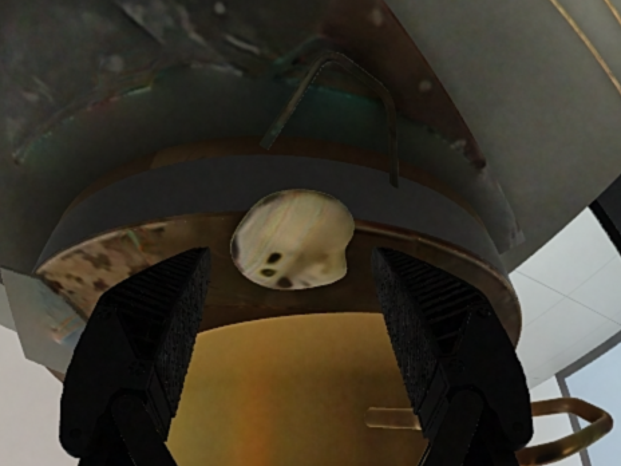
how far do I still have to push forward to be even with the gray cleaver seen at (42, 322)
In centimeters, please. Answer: Approximately 2.3 centimeters.
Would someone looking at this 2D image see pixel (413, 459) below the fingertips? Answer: Yes.
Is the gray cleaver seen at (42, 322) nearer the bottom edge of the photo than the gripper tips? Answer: Yes.
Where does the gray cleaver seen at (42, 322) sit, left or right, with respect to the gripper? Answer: Going by the photo, left.
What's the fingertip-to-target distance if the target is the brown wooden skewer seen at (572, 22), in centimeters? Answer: 20.5 centimeters in a straight line.
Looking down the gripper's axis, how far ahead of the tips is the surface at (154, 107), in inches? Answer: 2.2 inches from the fingertips.
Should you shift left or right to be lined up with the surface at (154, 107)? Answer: Should be left.
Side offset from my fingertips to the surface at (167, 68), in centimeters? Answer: 6.0 centimeters to the left, more or less.
